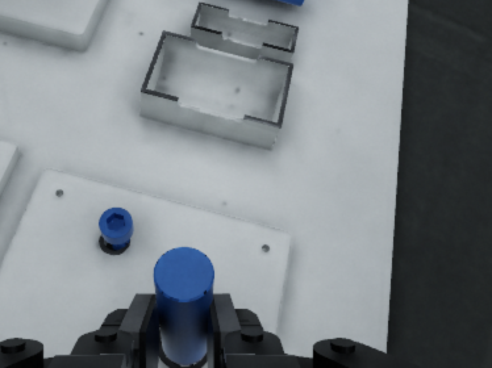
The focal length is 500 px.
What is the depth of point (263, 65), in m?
0.246
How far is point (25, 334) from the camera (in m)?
0.186
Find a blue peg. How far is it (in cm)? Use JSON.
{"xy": [190, 301], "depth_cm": 12.7}
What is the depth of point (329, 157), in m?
0.245
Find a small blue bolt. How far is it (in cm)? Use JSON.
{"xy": [113, 222], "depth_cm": 19.5}
